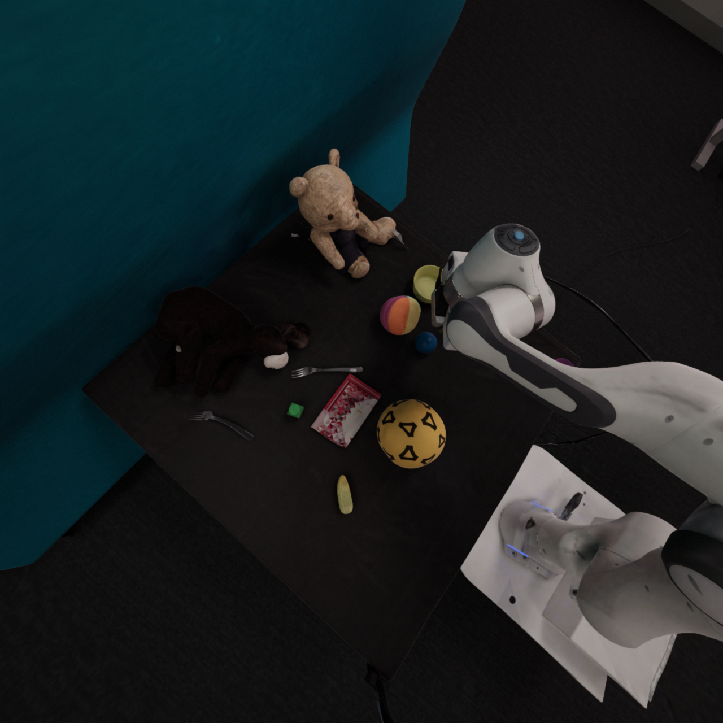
Out of the multicoloured ball located at (404, 309) and the dark brown plush toy located at (180, 317), the one further from the camera is the multicoloured ball.
From the lens, the tan teddy bear located at (314, 193) is about 26 inches away.
When the surface at (226, 538) and the surface at (77, 226) are compared by distance to the camera, the closer is the surface at (77, 226).
The distance between the camera and the surface at (582, 595) comes out to 22 inches.
Of the surface at (640, 488) and the surface at (557, 495), nearest the camera position is the surface at (557, 495).
